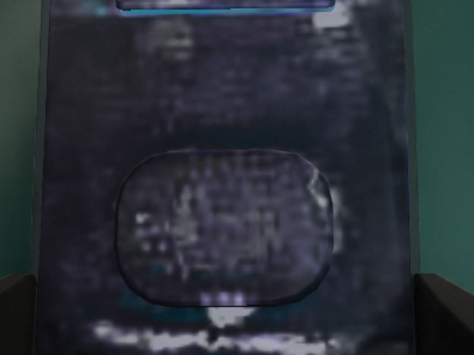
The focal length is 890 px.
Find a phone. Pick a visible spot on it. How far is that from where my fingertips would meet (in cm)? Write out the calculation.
Where the fingertips would meet: pixel (226, 318), depth ≈ 10.9 cm
Phone: pixel (165, 186), depth ≈ 10.6 cm
Forward = object depth - fingertip depth = 10.6 - 10.9 = -0.3 cm
Right of the fingertips ≈ -0.7 cm
Down from the fingertips ≈ -1.6 cm
Total distance = sqrt(forward^2 + right^2 + down^2) = sqrt((-0.3)^2 + (-0.7)^2 + (-1.6)^2) = 1.8 cm
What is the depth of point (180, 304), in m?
0.103
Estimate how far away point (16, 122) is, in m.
0.181
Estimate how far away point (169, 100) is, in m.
0.111
